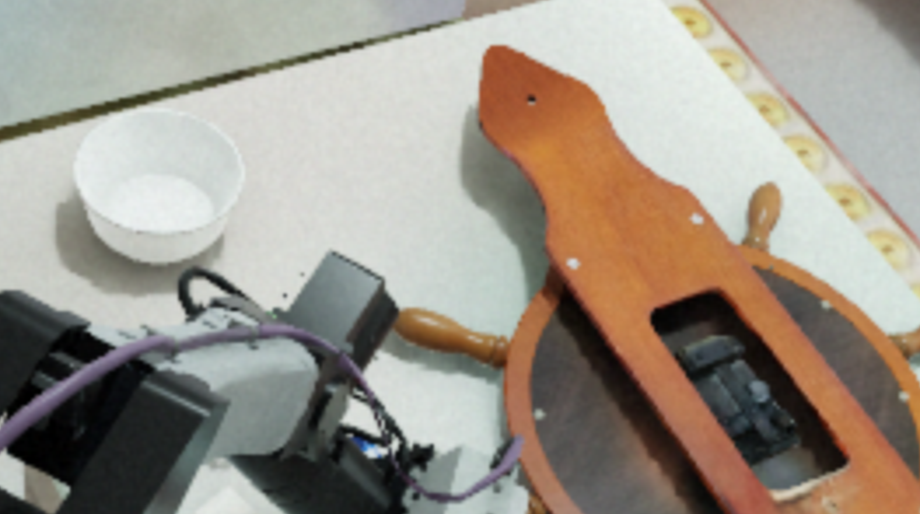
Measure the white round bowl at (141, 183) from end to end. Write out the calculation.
Real span: about 11.9 cm
Edge pixels: (77, 185), (244, 185)
Apparent span = 244 - 77 = 167 px
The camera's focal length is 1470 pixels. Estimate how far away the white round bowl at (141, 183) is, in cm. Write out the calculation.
Distance = focal length * real span / apparent span = 1470 * 11.9 / 167 = 104.7 cm
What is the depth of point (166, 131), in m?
1.116
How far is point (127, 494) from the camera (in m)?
0.499
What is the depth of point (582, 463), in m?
1.030
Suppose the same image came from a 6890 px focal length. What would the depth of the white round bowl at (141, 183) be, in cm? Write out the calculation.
Distance = focal length * real span / apparent span = 6890 * 11.9 / 167 = 491.0 cm
